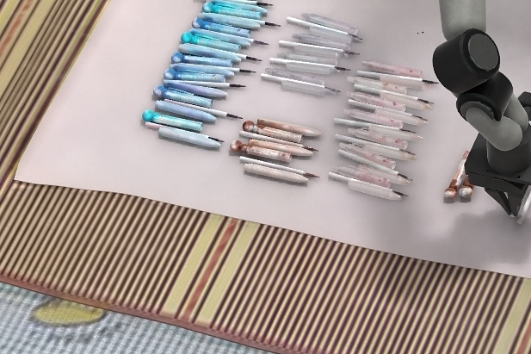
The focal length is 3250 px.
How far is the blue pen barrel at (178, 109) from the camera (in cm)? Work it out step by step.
Actual span ≈ 8.6 cm
Endpoints: (155, 103), (216, 119)
Span in the image = √((216 − 155)² + (119 − 103)²) = 63 px
Depth = focal length × actual span ÷ span in the image = 3250 × 8.6 ÷ 63 = 443.7 cm
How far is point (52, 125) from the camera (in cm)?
420.0
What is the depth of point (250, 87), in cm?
423.1
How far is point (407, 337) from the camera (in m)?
3.937
